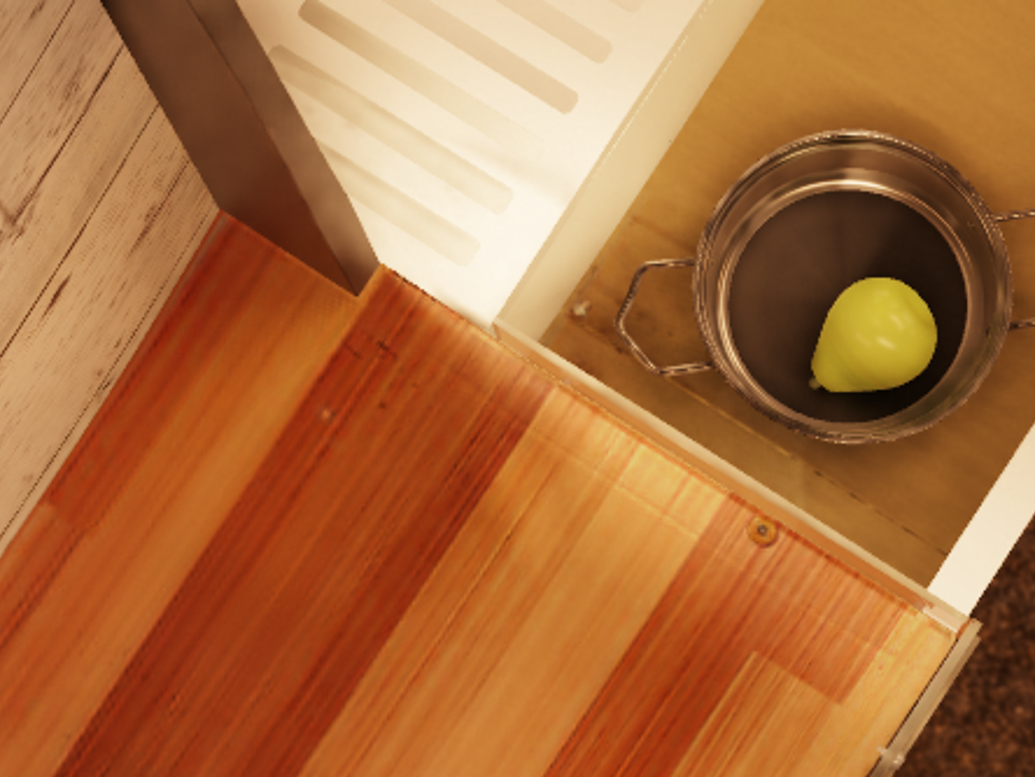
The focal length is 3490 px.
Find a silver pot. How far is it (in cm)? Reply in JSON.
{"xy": [751, 297], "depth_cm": 111.4}
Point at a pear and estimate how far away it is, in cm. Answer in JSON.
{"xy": [891, 323], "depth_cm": 107.5}
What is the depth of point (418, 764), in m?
1.001
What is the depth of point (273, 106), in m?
0.856
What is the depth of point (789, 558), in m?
1.002
